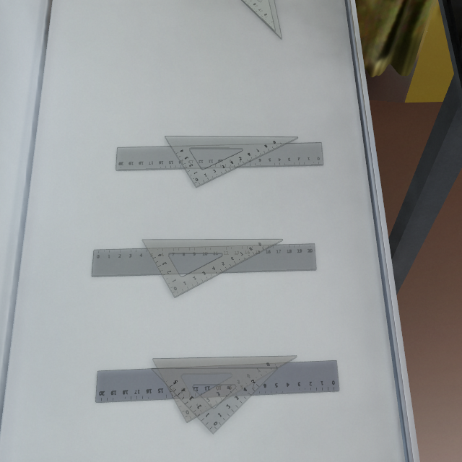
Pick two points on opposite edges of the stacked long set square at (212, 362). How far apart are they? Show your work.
True size ≈ 11.7 cm
Opposite edges: (155, 364), (289, 361)
Size in pixels = √((289 − 155)² + (364 − 361)²) = 134 px
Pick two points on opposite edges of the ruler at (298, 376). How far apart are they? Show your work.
True size ≈ 6.1 cm
Opposite edges: (268, 378), (338, 375)
Size in pixels = √((338 − 268)² + (378 − 375)²) = 70 px
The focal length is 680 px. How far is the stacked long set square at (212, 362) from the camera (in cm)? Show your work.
Distance = focal length × true size / size in pixels = 680 × 11.7 / 134 = 59.4 cm
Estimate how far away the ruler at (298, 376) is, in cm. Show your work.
Distance = focal length × true size / size in pixels = 680 × 6.1 / 70 = 59.3 cm
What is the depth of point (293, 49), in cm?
76.5
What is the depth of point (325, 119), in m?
0.724
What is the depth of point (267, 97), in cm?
73.4
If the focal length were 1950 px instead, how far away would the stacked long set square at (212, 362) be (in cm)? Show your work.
Distance = focal length × true size / size in pixels = 1950 × 11.7 / 134 = 170.3 cm
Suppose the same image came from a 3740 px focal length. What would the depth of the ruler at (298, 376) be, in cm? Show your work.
Distance = focal length × true size / size in pixels = 3740 × 6.1 / 70 = 325.9 cm
